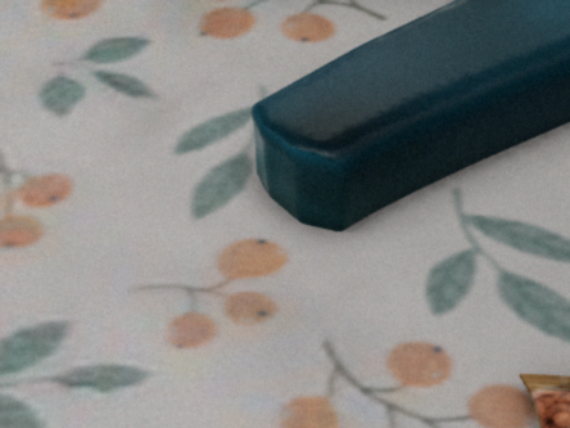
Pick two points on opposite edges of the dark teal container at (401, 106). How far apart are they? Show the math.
Actual span ≈ 5.9 cm
Edges: (446, 5), (511, 147)
Apparent span = √((511 - 446)² + (147 - 5)²) = 156 px
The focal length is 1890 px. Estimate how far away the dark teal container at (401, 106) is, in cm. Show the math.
Depth = focal length · actual span / apparent span = 1890 · 5.9 / 156 = 71.5 cm
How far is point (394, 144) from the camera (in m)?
0.649
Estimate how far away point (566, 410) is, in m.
0.575
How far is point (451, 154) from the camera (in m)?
0.671
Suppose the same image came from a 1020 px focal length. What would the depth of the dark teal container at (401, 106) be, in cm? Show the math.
Depth = focal length · actual span / apparent span = 1020 · 5.9 / 156 = 38.6 cm
